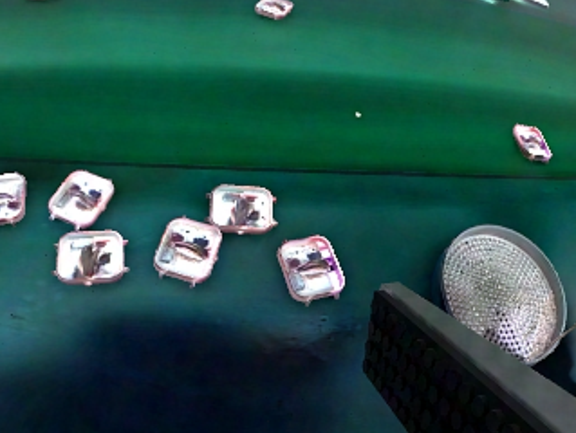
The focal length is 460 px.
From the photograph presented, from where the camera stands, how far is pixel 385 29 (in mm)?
557

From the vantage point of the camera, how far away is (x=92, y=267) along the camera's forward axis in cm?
28.4

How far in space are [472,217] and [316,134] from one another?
15.8 centimetres

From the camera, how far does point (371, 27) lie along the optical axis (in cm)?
55.3

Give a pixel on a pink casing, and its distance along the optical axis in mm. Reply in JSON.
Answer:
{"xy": [85, 204], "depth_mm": 317}

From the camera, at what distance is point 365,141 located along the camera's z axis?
41.8 cm

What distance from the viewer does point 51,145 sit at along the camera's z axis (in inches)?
13.72

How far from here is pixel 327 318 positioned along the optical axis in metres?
0.307

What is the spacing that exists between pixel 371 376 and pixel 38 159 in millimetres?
337

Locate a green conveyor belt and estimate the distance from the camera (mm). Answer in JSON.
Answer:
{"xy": [455, 100], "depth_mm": 487}

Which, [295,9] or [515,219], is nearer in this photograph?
[515,219]

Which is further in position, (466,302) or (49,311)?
(466,302)

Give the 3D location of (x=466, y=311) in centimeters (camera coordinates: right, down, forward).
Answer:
(13.2, 7.0, 31.7)

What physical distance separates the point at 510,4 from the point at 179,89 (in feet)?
2.124

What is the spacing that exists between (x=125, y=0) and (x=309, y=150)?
0.326 metres

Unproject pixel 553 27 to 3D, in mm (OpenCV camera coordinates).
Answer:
(498, -307, 696)

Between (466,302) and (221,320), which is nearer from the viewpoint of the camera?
(221,320)

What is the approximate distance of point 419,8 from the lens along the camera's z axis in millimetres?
621

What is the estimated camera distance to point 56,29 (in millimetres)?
452
